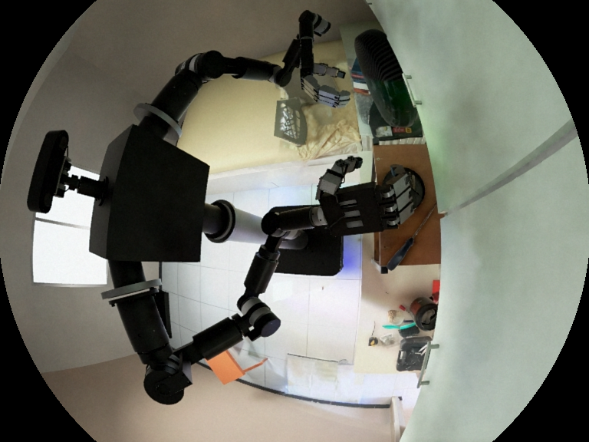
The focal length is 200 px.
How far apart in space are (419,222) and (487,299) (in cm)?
33.7

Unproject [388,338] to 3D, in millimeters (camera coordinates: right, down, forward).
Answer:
(559, 700, 987)

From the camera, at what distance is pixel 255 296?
0.596 m

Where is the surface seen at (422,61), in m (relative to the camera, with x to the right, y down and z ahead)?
(0.260, -0.324, 0.268)

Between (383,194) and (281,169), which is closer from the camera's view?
(383,194)

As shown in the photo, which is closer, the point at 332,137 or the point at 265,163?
the point at 332,137

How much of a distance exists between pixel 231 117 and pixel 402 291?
1.973 metres

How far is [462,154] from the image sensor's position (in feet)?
0.725

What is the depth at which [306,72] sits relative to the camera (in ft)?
1.559

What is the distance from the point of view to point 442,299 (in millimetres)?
302

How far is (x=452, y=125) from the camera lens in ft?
0.763

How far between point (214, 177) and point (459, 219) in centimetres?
203.1

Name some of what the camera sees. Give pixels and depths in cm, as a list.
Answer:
- black tool case (415, 346): 85.2 cm
- blue handled screwdriver (396, 260): 45.3 cm
- turquoise black brush (404, 330): 94.4 cm

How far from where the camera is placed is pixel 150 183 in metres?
0.372

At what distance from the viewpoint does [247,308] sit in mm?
543

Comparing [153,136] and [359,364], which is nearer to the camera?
[153,136]

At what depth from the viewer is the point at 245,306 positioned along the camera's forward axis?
1.804 feet

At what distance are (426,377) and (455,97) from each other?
1.729 feet
